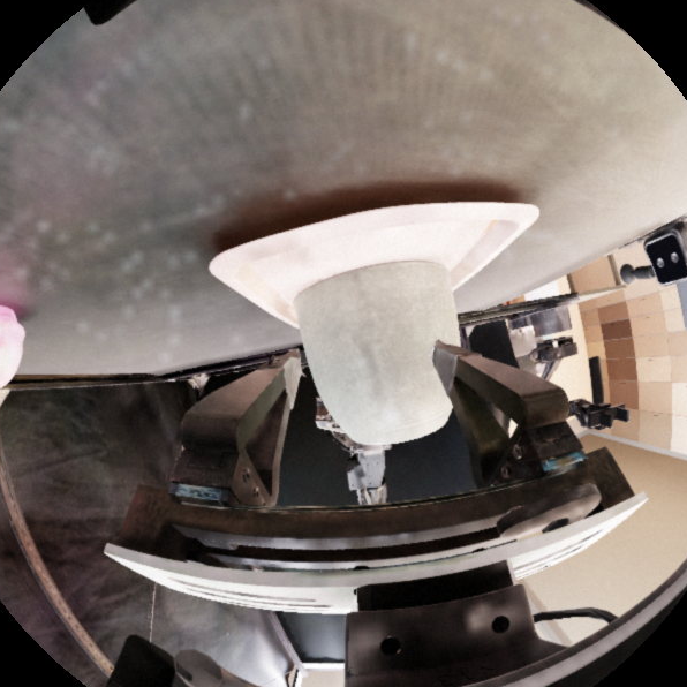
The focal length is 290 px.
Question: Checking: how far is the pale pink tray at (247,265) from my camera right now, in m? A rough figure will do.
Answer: Approximately 0.13 metres.

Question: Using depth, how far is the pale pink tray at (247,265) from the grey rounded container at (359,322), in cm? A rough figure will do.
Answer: Best guess: 7 centimetres.

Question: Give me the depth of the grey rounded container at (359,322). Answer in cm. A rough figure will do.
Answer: It's 17 centimetres away.

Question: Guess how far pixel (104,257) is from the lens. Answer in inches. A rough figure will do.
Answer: Its depth is about 3 inches.

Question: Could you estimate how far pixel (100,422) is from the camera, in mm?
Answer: Close to 388 millimetres.

